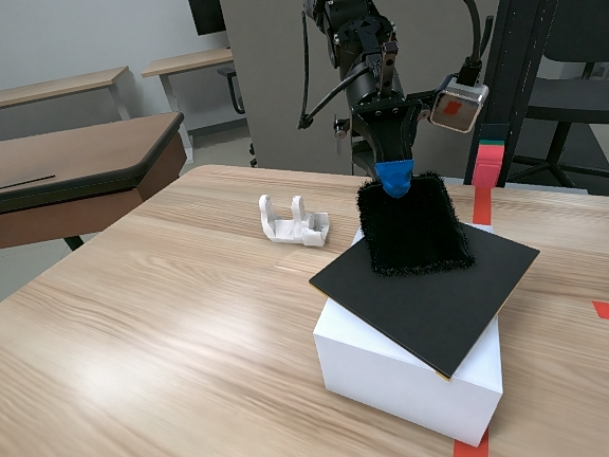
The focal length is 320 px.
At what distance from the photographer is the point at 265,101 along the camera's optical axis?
123.7 cm

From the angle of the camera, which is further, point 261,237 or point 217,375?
point 261,237

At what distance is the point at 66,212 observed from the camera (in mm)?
761

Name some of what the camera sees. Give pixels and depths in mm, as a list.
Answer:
- slab [436,323]: 210 mm
- white box [382,372]: 214 mm
- white plastic holder [318,224]: 446 mm

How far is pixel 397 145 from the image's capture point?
0.939ft

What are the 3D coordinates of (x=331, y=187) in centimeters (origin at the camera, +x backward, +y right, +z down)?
(-53.8, 4.4, -6.8)

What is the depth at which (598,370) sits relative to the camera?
0.838 feet

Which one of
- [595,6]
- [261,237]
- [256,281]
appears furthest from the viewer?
[595,6]

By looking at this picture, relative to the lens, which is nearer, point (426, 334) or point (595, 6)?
point (426, 334)

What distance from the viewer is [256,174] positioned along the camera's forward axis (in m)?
0.618

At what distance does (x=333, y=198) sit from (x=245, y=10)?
915mm

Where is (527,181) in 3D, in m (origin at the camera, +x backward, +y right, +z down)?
(-1.816, 1.222, -0.259)

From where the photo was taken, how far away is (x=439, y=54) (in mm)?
919

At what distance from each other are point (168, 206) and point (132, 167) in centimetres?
22.6

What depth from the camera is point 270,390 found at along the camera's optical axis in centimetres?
27.2

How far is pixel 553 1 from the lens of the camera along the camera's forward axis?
383mm

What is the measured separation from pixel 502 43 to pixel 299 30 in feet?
2.546

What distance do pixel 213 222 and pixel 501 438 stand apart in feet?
1.369
